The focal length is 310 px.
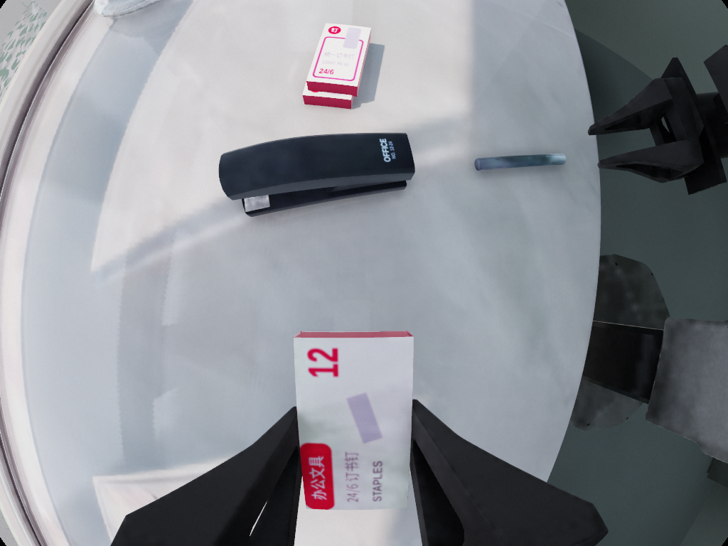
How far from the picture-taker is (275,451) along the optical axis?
0.222ft

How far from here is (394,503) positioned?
9.2 cm

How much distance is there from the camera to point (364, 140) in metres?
0.177

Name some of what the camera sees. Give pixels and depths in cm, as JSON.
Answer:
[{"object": "dark rod", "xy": [507, 162], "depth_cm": 21.6}, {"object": "staple box", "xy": [355, 404], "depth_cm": 9.4}, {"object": "black stapler", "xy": [351, 158], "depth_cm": 17.3}]

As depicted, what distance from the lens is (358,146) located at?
175mm

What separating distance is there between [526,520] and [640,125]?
29.9 cm

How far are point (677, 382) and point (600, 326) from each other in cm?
22.7

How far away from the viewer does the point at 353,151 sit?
17.4 centimetres

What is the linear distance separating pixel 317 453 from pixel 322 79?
227mm

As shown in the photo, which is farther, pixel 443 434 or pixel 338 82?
pixel 338 82

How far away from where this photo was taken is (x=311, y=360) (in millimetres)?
94

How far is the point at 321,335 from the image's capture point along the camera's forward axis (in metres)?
0.101

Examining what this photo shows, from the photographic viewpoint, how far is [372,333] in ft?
0.342

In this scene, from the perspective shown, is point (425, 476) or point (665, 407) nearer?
point (425, 476)

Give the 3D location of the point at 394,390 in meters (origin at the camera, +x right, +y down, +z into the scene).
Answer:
(0.010, 0.038, 0.094)

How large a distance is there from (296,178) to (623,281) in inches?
31.51

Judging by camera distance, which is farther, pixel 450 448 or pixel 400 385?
pixel 400 385

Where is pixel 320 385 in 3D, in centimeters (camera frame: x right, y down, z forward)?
(-1.4, 3.6, 9.4)
